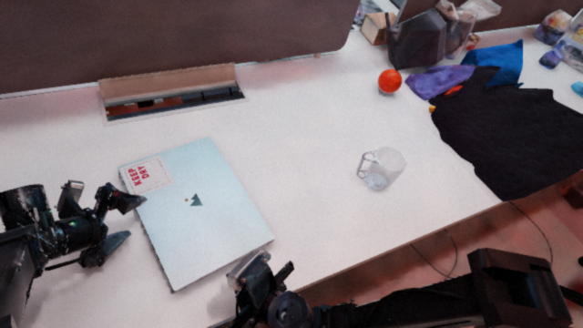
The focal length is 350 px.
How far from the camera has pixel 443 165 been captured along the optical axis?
1.016 meters

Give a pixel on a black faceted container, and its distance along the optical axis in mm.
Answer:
[403,46], 1220 mm

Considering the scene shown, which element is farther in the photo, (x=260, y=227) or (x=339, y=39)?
(x=339, y=39)

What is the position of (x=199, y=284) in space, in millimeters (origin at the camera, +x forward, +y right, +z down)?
(692, -180, 237)

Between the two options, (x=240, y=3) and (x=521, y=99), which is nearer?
(x=240, y=3)

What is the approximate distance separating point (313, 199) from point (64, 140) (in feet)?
2.009

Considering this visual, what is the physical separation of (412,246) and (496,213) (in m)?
0.604

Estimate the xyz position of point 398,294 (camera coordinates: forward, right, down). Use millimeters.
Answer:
(457, 139, 170)

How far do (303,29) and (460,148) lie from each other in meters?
0.603

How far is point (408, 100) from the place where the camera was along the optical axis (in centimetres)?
117.3

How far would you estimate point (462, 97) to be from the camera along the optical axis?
1203mm

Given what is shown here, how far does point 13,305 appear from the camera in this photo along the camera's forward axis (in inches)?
13.20

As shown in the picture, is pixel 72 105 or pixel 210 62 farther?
pixel 210 62

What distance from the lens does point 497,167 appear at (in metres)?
1.031

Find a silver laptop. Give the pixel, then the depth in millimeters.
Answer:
(176, 214), 748 millimeters

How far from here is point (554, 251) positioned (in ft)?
6.061

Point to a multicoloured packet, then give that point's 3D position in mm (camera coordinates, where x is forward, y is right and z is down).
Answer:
(552, 28), at (1564, 1159, -601)

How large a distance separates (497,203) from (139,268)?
91.0cm

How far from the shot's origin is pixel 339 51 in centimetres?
127.7

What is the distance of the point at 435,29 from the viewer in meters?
1.169

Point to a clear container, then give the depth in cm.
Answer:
(375,178), 86.7 cm
